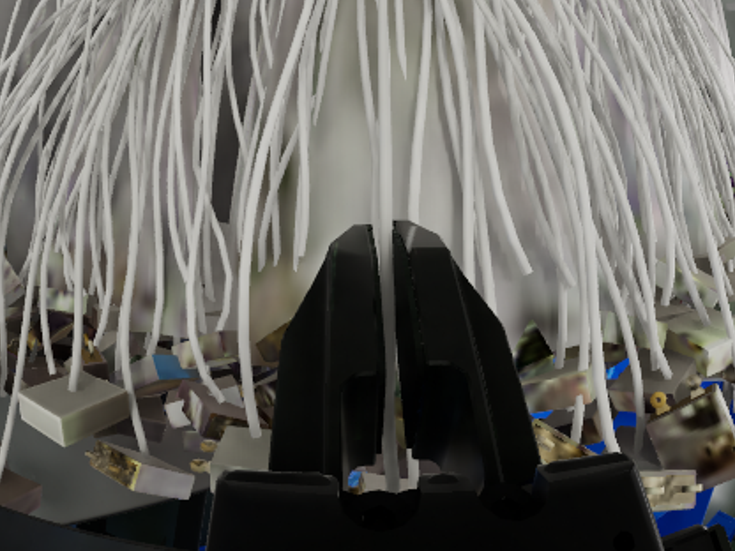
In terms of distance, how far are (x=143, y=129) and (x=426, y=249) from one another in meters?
0.183

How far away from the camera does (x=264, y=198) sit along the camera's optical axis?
197mm

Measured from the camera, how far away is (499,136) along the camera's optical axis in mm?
154

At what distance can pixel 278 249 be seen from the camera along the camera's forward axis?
0.597 ft

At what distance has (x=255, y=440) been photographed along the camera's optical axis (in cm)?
12.4

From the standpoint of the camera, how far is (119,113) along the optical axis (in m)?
0.199

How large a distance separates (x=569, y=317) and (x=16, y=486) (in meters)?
0.212

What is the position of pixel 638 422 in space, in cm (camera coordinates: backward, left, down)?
(-12.3, -9.1, 4.9)

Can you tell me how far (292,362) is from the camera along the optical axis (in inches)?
2.61

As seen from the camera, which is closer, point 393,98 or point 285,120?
point 393,98

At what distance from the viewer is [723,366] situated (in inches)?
4.43

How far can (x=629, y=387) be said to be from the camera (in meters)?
0.132

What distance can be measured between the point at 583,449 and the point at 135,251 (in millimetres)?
157

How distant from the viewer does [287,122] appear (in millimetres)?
187

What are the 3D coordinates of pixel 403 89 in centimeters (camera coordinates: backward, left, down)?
(-15.3, -1.3, -6.9)

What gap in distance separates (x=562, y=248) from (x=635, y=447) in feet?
0.247

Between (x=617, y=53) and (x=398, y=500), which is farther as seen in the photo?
(x=617, y=53)

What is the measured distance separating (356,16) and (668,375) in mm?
182

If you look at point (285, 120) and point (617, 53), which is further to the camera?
point (285, 120)

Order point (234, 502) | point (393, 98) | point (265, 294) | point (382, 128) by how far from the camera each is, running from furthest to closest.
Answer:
point (265, 294) > point (393, 98) > point (382, 128) > point (234, 502)

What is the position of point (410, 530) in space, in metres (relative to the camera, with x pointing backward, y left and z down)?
(-0.027, -0.003, 0.017)

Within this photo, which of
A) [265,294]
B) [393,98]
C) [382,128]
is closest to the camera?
[382,128]
